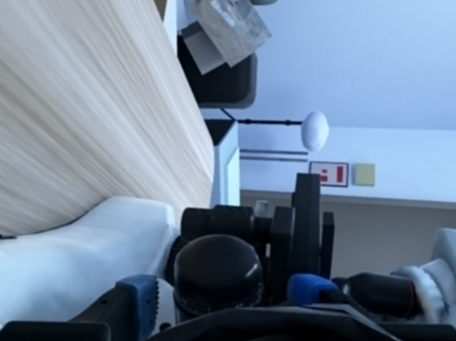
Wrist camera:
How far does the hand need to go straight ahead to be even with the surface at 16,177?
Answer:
6.0 centimeters
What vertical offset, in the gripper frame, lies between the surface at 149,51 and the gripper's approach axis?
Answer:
up by 12.0 centimeters
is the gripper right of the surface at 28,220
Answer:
yes
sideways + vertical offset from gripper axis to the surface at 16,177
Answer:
left by 12.1 centimeters, then up by 4.1 centimeters
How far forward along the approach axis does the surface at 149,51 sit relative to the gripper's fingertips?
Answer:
28.1 centimeters
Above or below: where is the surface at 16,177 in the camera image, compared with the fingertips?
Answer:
above
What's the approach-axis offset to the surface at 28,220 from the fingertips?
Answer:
6.6 centimeters
